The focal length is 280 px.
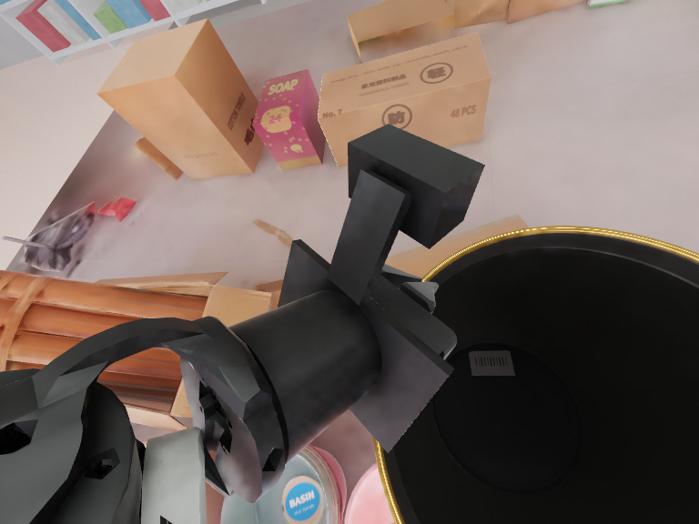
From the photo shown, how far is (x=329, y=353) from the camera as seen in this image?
0.367 feet

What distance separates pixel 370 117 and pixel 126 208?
1406 millimetres

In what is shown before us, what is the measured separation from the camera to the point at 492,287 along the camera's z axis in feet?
0.891

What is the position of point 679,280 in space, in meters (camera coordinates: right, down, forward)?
(0.216, 0.012, 0.186)

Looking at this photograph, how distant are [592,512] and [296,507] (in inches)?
26.03

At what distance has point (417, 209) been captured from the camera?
0.312 feet

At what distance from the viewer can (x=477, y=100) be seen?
1.030 m

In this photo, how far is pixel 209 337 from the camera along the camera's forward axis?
86 mm

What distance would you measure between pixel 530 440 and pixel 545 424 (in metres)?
0.029

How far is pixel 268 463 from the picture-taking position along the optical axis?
90 millimetres

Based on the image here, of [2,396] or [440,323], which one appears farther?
[440,323]

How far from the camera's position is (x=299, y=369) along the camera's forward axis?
102 millimetres

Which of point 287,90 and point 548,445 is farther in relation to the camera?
point 287,90

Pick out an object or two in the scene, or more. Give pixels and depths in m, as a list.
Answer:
- tall carton (189, 109): 1.177 m
- pink carton (290, 103): 1.197 m

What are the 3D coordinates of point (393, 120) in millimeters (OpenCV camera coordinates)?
(173, -553, 1114)

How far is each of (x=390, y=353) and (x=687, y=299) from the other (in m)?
0.217

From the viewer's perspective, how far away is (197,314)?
0.813 m
